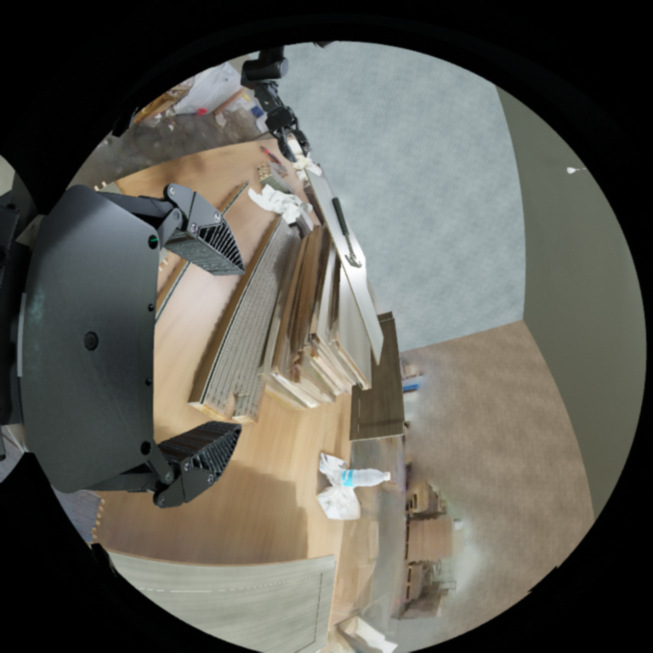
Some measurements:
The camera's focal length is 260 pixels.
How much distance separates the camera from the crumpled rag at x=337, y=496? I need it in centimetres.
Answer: 73 cm
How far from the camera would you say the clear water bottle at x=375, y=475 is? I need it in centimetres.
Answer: 77 cm
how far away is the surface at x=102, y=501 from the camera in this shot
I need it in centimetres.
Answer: 18 cm
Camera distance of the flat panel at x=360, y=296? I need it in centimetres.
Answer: 82 cm
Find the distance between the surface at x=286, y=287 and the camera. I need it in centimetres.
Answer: 80 cm
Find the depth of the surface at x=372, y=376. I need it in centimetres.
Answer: 126 cm
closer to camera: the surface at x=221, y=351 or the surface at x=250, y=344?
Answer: The surface at x=221, y=351
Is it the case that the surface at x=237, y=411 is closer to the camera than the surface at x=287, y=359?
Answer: Yes
